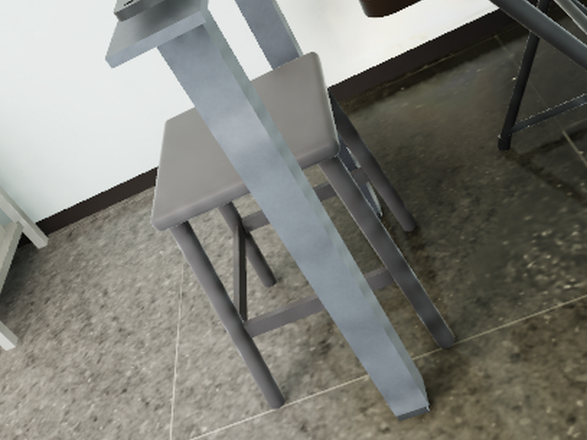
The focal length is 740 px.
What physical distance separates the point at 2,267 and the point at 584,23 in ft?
4.95

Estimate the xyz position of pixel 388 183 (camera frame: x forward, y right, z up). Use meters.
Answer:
(1.416, 0.182, 0.069)

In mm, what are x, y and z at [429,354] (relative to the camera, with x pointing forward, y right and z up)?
(1256, 229, -227)

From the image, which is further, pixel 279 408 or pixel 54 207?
pixel 54 207

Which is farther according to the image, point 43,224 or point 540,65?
point 43,224

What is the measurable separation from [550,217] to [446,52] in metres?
0.72

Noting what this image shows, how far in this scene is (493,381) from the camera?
1162 millimetres

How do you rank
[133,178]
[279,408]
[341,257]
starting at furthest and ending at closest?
1. [133,178]
2. [279,408]
3. [341,257]

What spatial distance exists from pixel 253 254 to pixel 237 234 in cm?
9.2

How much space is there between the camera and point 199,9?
67.3 cm

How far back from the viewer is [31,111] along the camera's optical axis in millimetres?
1957

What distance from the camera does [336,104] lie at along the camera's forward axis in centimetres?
128.5

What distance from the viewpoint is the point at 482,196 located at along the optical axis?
1479 millimetres

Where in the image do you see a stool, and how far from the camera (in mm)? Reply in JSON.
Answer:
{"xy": [206, 183], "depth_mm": 1079}

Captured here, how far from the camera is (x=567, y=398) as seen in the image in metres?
1.09

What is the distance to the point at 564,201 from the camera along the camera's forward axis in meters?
1.37

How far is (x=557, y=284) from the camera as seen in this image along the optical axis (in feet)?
4.08

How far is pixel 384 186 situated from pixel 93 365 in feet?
2.52
